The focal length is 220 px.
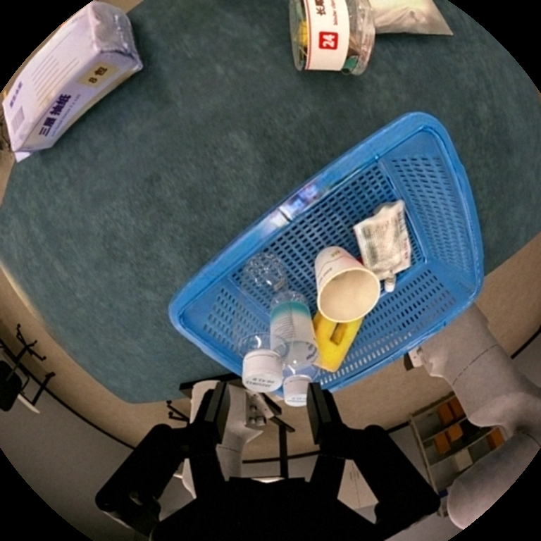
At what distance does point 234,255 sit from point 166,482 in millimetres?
168

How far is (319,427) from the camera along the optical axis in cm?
9.4

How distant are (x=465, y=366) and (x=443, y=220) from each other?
0.218 metres

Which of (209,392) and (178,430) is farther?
(209,392)

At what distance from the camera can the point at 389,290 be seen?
303 millimetres

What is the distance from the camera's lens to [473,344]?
22.4 centimetres

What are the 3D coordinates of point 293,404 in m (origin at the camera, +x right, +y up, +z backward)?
(0.023, -0.134, -0.194)

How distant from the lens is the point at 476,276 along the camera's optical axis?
0.200 m

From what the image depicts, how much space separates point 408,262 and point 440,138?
0.194m

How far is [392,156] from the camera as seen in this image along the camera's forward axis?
0.209 meters

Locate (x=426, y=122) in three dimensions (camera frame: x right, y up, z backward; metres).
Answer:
(0.130, 0.123, -0.124)

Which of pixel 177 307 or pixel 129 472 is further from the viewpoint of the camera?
pixel 177 307

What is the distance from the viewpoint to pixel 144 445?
0.069 metres

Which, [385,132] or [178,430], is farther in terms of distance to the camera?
[385,132]

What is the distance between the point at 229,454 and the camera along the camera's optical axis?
0.981ft

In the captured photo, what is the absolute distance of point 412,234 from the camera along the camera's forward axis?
10.81 inches

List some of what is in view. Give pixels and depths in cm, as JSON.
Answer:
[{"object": "white pouch", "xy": [386, 232], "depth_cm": 24.5}, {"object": "white paper cup", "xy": [339, 287], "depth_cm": 29.1}, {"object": "blue plastic basket", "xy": [318, 191], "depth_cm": 15.8}, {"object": "clear plastic bottle", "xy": [263, 280], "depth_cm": 22.1}]

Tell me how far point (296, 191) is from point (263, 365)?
0.129 m
